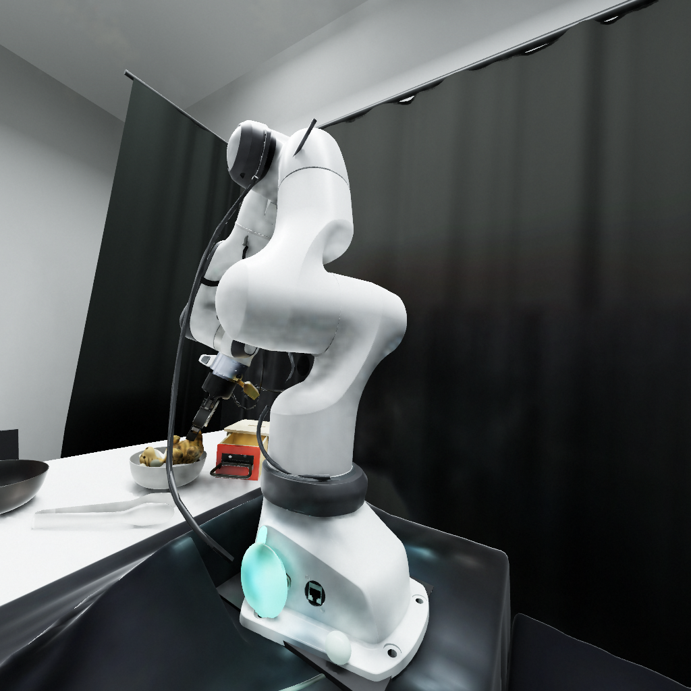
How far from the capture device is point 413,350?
3.780 ft

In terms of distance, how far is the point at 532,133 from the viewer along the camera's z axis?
1.021 metres

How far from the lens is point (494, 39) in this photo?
131.3cm

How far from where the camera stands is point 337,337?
14.65 inches

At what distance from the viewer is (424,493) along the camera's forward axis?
3.560 ft

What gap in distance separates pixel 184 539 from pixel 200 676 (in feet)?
0.367

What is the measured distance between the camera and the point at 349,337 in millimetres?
375

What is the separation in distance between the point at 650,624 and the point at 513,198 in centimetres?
124.7

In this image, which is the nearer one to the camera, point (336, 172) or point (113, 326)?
point (336, 172)

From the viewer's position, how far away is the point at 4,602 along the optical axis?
1.280 ft

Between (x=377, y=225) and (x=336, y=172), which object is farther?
(x=377, y=225)

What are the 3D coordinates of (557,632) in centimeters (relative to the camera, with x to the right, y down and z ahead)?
(28.7, 39.0, 42.1)

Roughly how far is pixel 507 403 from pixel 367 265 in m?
0.726

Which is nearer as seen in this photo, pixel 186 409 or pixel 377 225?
pixel 377 225

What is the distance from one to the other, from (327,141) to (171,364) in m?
1.331

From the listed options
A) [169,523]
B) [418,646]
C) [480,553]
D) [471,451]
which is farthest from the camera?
[471,451]

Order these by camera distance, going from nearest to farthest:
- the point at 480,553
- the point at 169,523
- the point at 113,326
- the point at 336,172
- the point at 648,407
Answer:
1. the point at 336,172
2. the point at 480,553
3. the point at 169,523
4. the point at 648,407
5. the point at 113,326

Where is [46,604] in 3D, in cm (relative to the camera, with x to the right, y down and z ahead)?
(-30.7, 26.7, 31.8)

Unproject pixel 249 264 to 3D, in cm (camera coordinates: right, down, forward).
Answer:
(-10.5, -8.9, 33.8)

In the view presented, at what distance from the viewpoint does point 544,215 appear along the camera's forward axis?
0.979 metres

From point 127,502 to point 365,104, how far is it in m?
1.950

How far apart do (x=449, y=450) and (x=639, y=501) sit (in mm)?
489

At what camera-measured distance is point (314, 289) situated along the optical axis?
0.351 meters
